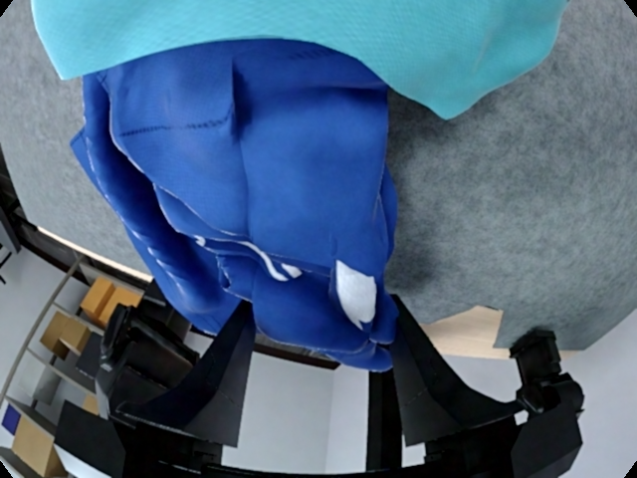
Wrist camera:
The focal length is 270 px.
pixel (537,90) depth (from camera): 114 mm
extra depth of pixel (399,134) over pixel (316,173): 76 mm
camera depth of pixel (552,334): 284 mm
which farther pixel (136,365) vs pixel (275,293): Pixel (136,365)
